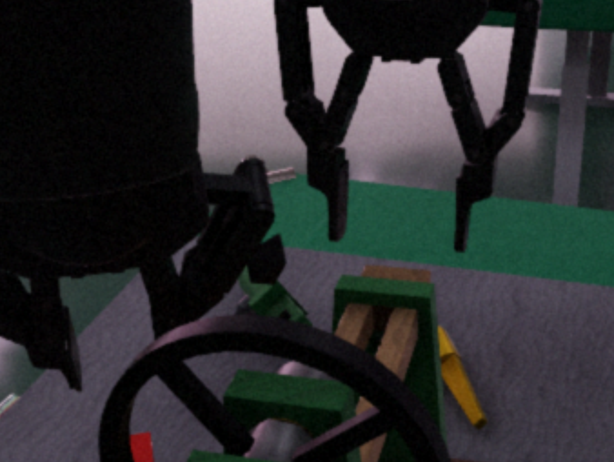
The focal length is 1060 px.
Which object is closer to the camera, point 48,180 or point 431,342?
point 48,180

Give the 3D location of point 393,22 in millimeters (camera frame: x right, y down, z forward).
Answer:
(39, -93, 479)

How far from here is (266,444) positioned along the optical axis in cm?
33.3

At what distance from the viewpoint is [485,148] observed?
0.494m

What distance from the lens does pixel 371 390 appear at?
307 millimetres

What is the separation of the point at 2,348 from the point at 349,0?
1915 millimetres

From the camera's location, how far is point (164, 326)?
40.0 centimetres

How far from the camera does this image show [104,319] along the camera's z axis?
0.718 m

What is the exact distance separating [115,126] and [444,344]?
1.366 ft

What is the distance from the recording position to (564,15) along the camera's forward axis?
7.266 feet

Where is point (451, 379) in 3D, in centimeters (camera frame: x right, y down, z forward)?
(8.5, 8.7, 62.6)

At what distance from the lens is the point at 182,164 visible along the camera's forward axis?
298 millimetres

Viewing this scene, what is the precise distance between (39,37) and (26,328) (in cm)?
17.9

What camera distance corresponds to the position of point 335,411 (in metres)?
0.338

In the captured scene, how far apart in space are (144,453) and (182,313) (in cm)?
12.3
